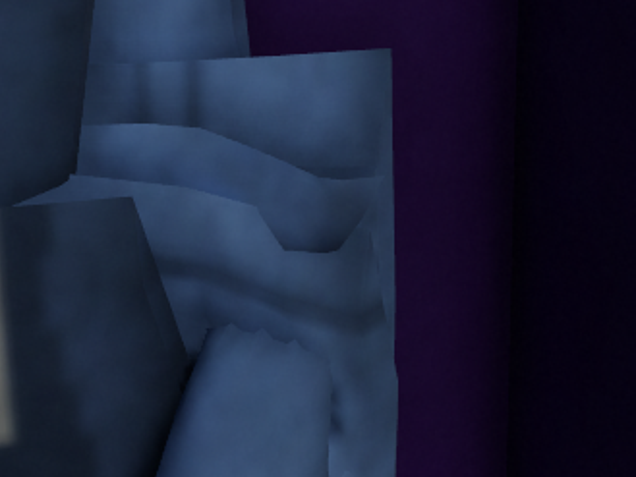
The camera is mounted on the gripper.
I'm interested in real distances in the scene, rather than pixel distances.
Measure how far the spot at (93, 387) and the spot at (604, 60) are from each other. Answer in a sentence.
From the spot at (93, 387) to the spot at (604, 60) it is 62 millimetres.

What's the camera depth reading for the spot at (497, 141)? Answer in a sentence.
Relative to the camera, the spot at (497, 141) sits at a depth of 174 millimetres.

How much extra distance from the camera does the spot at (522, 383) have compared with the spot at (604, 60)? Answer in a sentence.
The additional distance from the camera to the spot at (522, 383), beyond the spot at (604, 60), is 34 millimetres.

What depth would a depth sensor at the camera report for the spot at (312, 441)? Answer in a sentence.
The spot at (312, 441) lies at roughly 117 millimetres from the camera.

